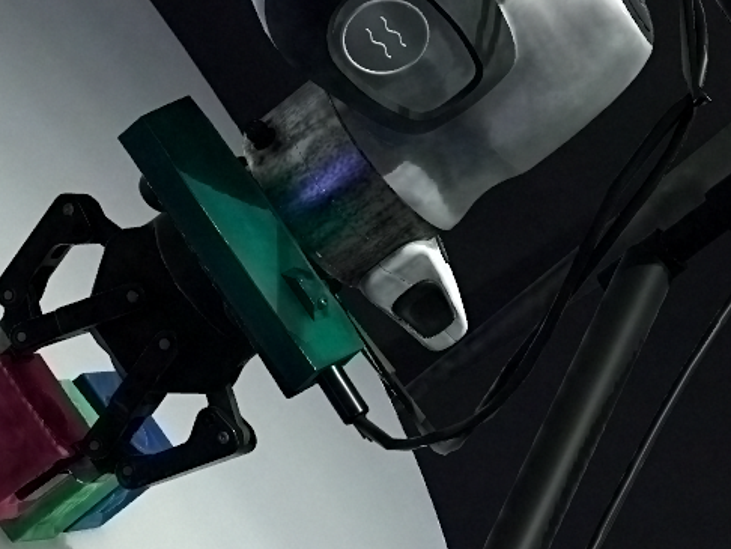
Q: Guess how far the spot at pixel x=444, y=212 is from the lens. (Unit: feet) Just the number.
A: 7.1
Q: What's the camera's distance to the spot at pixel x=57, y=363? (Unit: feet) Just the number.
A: 8.3
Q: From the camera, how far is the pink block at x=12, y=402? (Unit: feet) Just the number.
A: 7.3
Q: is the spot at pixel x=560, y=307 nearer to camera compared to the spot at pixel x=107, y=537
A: Yes.
